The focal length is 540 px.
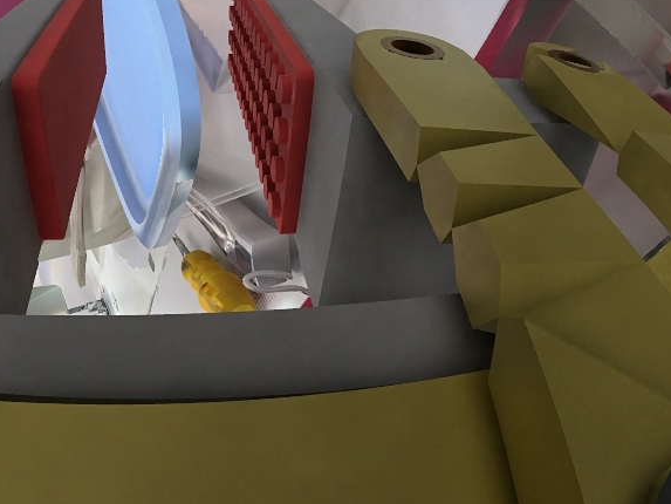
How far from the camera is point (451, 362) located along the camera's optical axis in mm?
26

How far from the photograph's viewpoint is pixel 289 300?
0.838 feet

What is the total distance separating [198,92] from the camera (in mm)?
122

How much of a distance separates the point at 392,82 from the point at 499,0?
0.350 feet

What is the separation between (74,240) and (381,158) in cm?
30.6

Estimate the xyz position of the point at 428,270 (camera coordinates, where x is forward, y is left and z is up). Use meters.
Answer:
(0.057, -0.010, -0.002)

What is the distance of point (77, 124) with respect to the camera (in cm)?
6.7

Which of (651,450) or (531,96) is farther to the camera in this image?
(531,96)

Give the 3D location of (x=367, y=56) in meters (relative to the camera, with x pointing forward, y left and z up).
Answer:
(0.042, -0.003, 0.016)

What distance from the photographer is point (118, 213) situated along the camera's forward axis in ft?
1.148

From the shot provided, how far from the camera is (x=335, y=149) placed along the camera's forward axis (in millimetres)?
49

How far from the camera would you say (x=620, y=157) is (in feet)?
0.132

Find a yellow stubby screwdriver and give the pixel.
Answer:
(213, 297)

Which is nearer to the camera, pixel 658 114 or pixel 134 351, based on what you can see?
pixel 134 351

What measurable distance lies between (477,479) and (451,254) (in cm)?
3.8

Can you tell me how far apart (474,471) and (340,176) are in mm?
32

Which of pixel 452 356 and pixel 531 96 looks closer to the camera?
pixel 452 356

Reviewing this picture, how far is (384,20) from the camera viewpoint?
156mm
